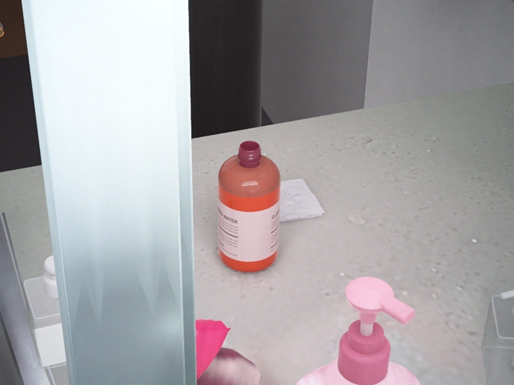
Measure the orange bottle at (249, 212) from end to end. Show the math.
Real size ~ 15.4 cm
Edge pixels: (249, 140), (249, 272)
Size in pixels = 272 - 140 = 132 px
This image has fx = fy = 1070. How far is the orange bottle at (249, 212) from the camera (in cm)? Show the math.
Distance = focal length * real size / size in pixels = 1070 * 15.4 / 132 = 124.8 cm
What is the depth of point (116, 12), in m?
0.403
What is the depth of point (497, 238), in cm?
127.6
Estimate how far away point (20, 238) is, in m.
1.261
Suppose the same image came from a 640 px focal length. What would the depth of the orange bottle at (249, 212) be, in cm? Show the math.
Distance = focal length * real size / size in pixels = 640 * 15.4 / 132 = 74.7 cm
